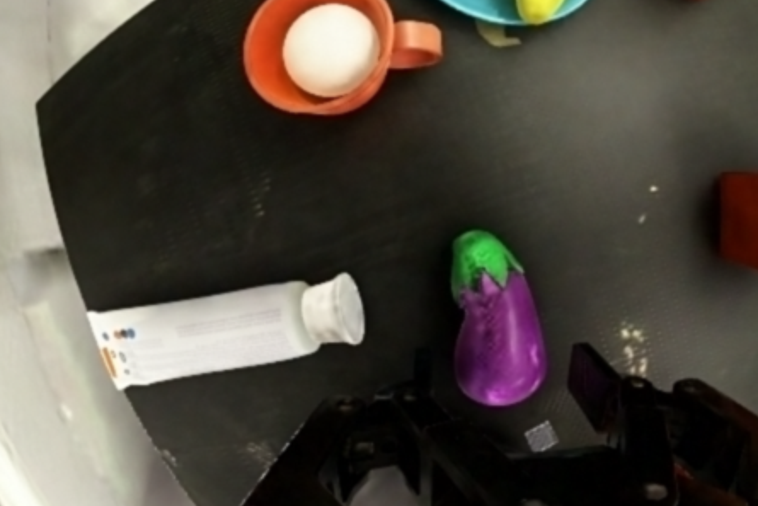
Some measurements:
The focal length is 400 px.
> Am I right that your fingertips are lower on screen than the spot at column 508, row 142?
yes
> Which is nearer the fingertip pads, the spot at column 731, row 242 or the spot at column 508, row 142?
the spot at column 508, row 142
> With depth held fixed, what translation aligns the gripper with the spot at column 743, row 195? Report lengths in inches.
right by 5.0 in; up by 3.0 in
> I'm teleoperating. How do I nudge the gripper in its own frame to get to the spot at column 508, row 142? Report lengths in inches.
right by 0.2 in; up by 3.7 in; forward by 1.1 in
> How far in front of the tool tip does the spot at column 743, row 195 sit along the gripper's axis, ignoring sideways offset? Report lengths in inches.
0.2 in
